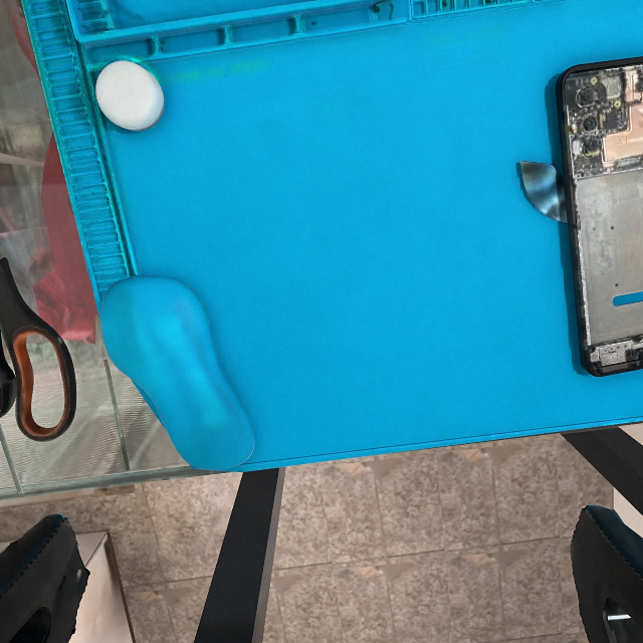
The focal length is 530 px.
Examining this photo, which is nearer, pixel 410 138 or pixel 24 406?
pixel 410 138

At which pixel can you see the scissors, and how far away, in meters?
(11, 298), 0.300 meters

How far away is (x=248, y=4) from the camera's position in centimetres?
26.9

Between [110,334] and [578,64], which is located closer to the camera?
[578,64]

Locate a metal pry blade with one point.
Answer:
(548, 177)

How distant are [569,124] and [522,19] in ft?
0.192

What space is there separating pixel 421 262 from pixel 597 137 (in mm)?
109

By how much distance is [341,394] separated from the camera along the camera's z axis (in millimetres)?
317

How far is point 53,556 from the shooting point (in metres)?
0.088

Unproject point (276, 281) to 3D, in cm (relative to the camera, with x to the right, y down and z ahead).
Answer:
(-2.6, -2.3, 30.1)

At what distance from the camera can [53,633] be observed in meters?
0.087

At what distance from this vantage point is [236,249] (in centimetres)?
29.7

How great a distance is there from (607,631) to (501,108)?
0.260 m

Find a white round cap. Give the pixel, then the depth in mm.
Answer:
(139, 88), 267 mm

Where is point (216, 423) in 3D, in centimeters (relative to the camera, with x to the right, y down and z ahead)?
(-6.3, 6.1, 31.3)

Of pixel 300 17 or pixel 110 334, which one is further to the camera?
pixel 110 334

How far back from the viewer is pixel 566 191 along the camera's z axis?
0.284m

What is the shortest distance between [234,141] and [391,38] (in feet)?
0.319

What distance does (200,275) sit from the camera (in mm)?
301

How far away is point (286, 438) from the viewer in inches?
12.73
